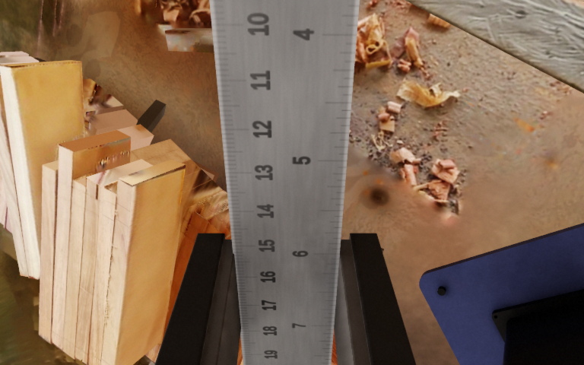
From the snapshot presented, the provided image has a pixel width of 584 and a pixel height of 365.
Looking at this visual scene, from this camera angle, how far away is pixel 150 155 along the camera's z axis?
535mm

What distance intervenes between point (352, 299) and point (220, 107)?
4.7 centimetres

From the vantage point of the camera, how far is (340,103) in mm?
87

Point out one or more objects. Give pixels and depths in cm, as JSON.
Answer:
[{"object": "pale wooden block", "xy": [105, 246], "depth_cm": 46.6}, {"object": "orange-brown wooden block", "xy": [182, 245], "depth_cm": 52.6}]

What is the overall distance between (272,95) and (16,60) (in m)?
0.668

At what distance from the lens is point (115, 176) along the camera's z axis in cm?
46.9

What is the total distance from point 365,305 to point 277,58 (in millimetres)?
51

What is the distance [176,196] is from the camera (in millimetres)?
494

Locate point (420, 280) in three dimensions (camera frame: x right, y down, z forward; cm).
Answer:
(26.6, 20.2, 95.0)

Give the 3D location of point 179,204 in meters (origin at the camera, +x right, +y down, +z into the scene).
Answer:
(-0.124, 0.025, 0.505)

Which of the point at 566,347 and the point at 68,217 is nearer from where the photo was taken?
the point at 68,217

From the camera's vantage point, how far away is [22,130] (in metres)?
0.476

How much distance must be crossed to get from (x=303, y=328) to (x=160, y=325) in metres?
0.496

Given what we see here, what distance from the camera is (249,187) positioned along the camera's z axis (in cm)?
9.7

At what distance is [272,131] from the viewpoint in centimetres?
9.0

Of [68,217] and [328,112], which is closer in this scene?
[328,112]

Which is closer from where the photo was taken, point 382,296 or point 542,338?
point 382,296

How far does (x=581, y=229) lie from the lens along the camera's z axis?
0.789 meters
